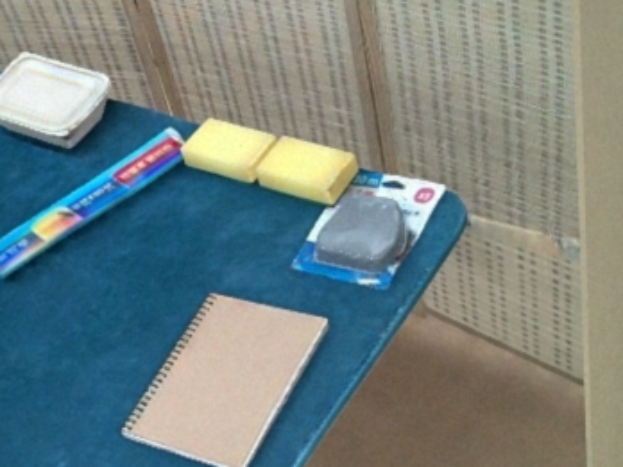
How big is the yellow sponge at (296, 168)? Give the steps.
Actual size ~ 11.4 cm
Endpoints: (263, 160), (350, 183)
Size in the image = sqrt((350 - 263)**2 + (183 - 160)**2) = 90 px
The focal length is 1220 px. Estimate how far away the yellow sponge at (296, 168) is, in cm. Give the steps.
Depth = focal length * actual size / size in the image = 1220 * 11.4 / 90 = 154.5 cm
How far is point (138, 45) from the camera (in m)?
2.264
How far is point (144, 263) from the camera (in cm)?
149.1
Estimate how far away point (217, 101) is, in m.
2.241
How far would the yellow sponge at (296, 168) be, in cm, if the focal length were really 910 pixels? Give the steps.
Depth = focal length * actual size / size in the image = 910 * 11.4 / 90 = 115.3 cm
